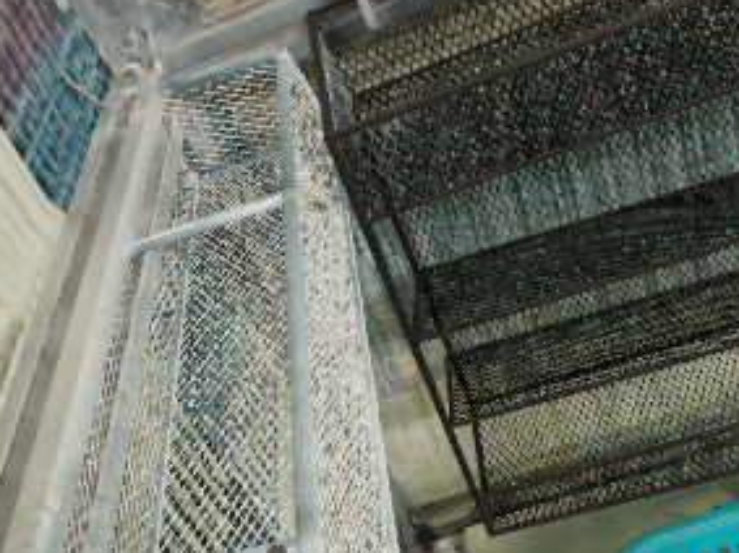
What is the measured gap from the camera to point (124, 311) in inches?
12.87

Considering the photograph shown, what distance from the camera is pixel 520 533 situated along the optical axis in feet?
2.112

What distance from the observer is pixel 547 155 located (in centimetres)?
39.5

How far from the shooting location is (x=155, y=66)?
0.467 m

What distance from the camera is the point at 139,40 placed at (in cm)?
47.1

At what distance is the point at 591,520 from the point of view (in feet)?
2.074

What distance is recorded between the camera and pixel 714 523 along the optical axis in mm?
477

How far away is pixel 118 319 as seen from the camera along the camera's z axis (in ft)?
1.043

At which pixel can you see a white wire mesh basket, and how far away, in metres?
(306, 455), 0.207 metres
